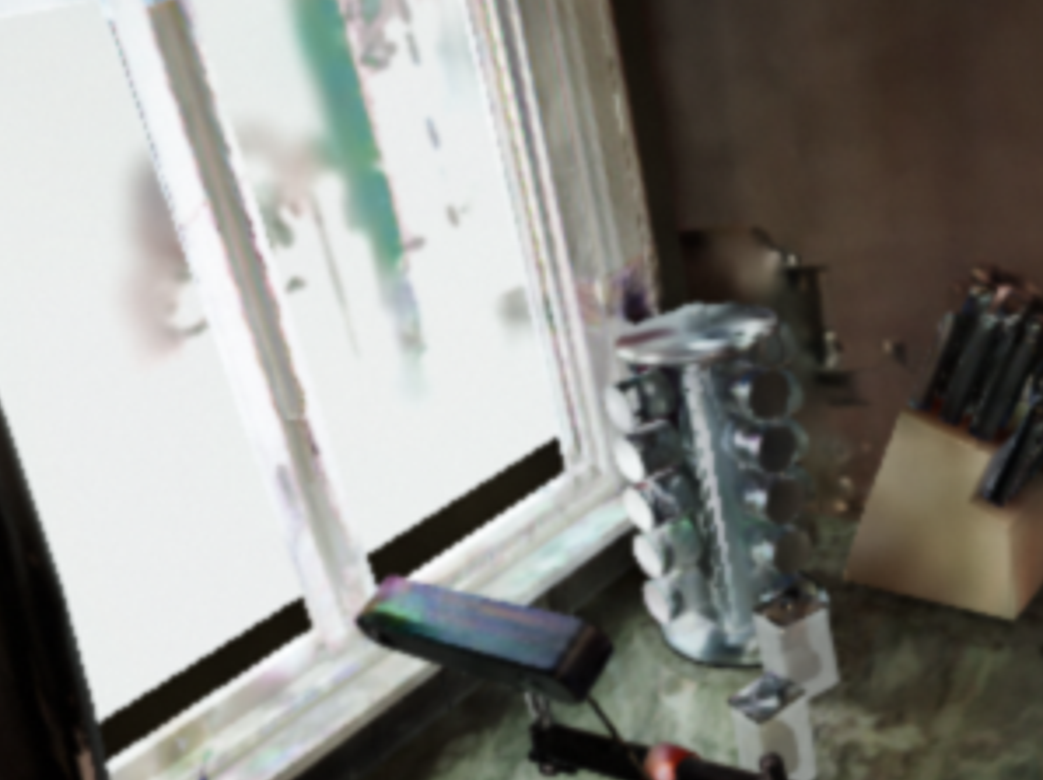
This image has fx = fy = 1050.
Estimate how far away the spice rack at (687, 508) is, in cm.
106.4
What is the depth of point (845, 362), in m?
1.207
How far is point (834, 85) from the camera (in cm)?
108.0
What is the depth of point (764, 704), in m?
0.876
